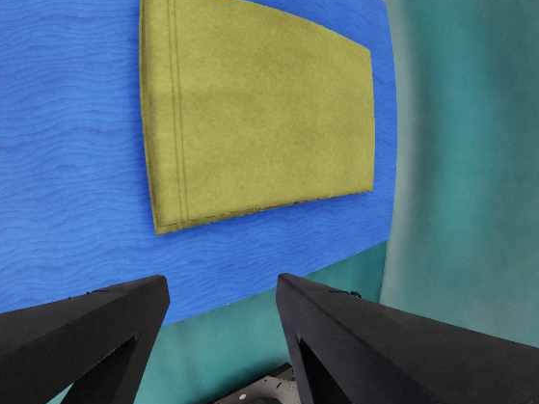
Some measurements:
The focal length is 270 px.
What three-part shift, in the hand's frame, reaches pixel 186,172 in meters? Left 0.026 metres, up 0.018 metres, forward 0.091 metres.
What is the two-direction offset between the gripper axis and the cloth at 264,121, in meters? Right 0.024 metres, up 0.048 metres.
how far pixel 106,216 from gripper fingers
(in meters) 0.110 metres.
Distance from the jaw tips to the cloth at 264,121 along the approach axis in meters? 0.126 metres.
